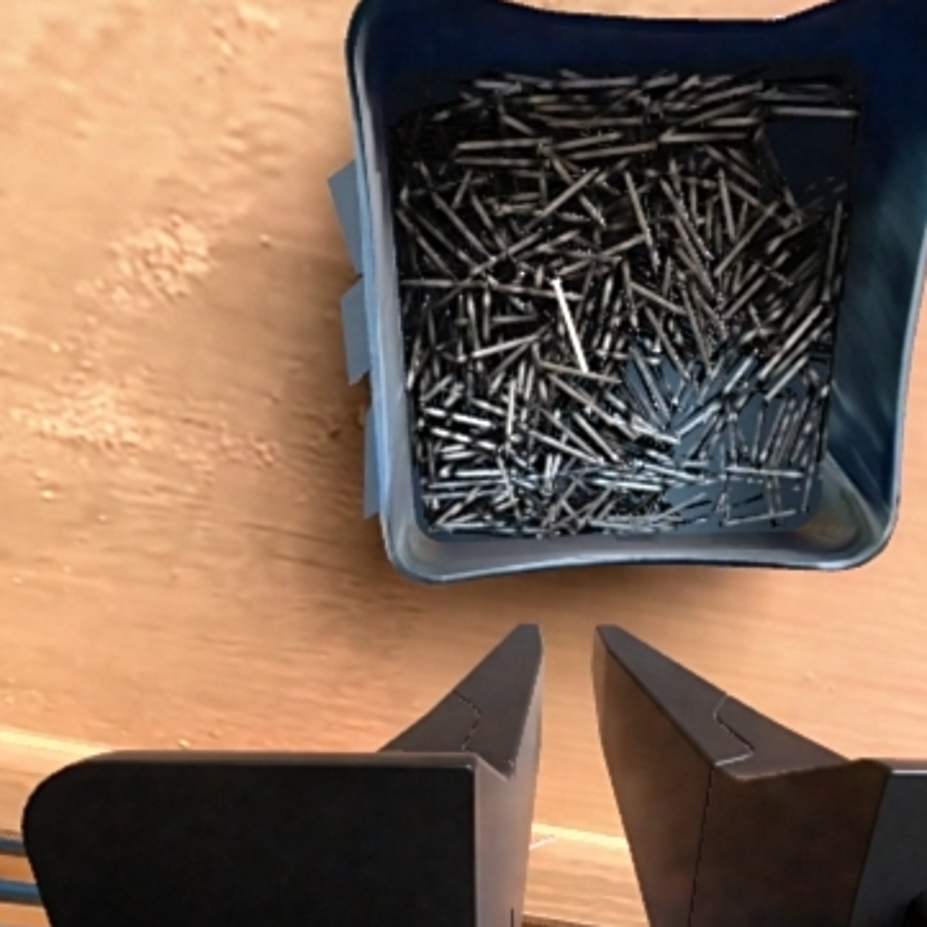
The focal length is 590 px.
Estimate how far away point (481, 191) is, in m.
0.125
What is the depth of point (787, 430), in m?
0.144
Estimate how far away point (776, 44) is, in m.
0.114
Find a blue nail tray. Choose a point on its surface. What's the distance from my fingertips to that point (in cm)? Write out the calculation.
Where the fingertips would meet: at (568, 656), depth ≈ 11.1 cm
Blue nail tray: at (902, 52), depth ≈ 11.0 cm
Ahead = object depth − fingertip depth = 11.0 − 11.1 = -0.1 cm
Right of the fingertips ≈ 6.3 cm
Down from the fingertips ≈ -11.3 cm
Straight-line distance = √(ahead² + right² + down²) = √((-0.1)² + 6.3² + (-11.3)²) = 12.9 cm
